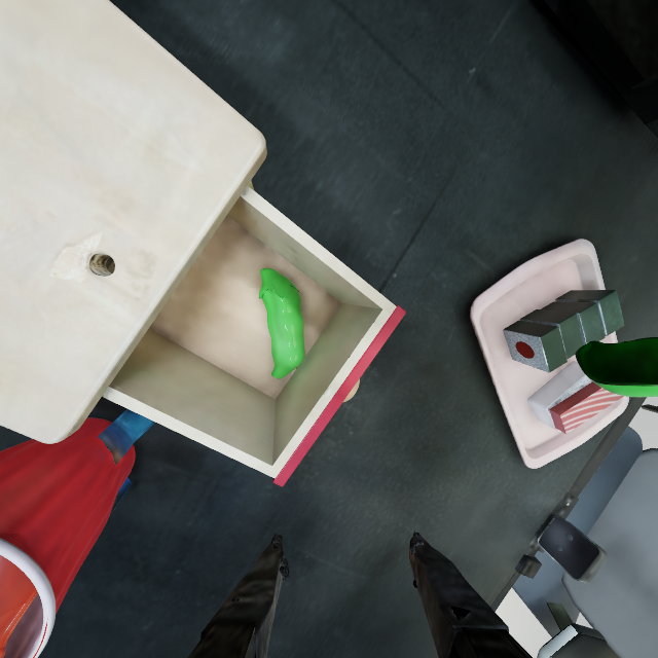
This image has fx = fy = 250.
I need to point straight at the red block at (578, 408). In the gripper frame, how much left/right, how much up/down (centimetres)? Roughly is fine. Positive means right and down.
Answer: (24, 5)
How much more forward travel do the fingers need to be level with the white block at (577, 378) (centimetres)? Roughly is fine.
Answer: 17
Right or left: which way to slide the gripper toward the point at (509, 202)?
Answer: right
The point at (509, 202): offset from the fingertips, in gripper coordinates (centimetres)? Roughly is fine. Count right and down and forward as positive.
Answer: (17, -14, 21)
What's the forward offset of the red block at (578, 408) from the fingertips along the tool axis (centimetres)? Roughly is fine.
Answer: 14
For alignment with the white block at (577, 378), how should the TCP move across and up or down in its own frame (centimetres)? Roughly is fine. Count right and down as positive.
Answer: (25, 3)
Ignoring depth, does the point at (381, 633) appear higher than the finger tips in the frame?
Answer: no
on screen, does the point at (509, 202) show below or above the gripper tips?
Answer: above
